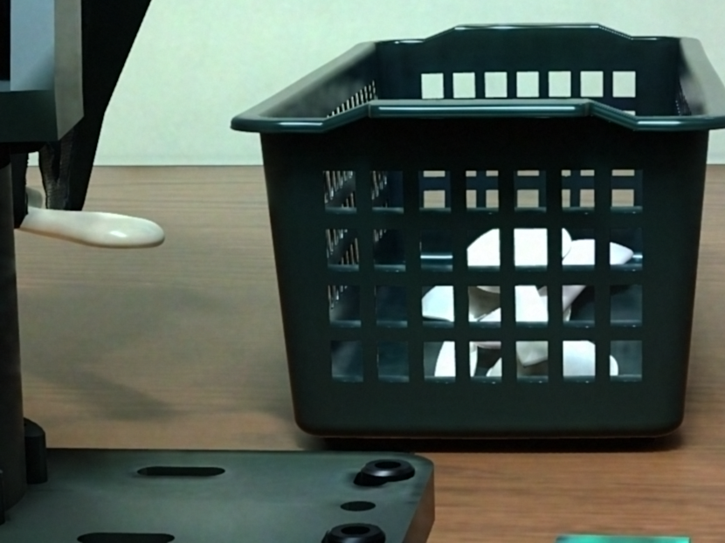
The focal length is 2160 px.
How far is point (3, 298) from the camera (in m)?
0.36
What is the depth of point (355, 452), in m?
0.40
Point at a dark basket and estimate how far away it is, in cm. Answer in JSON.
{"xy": [351, 343], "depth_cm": 66.6}
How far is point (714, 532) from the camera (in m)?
0.48
